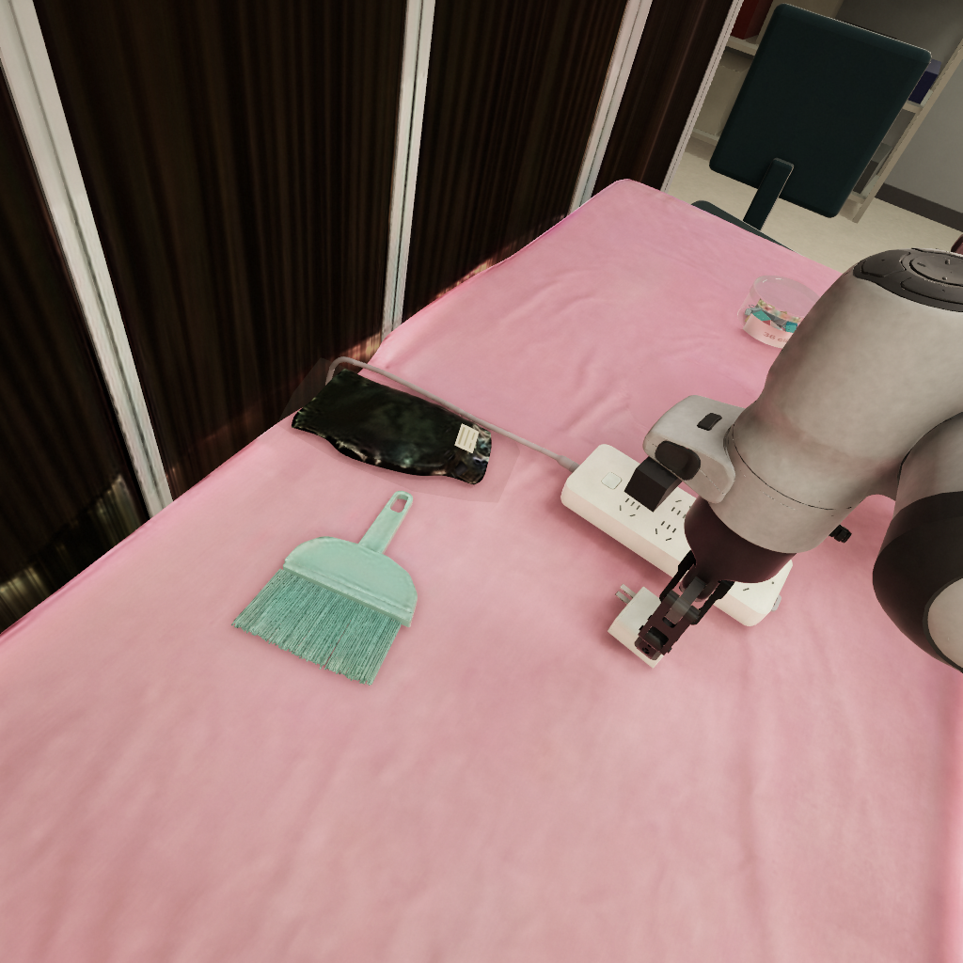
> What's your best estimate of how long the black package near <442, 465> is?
10.1 inches
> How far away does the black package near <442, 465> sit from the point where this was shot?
26.1 inches
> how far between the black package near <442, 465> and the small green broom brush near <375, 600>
6.7 inches
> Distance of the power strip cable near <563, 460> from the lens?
27.4 inches
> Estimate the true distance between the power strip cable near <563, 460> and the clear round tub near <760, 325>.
18.2 inches
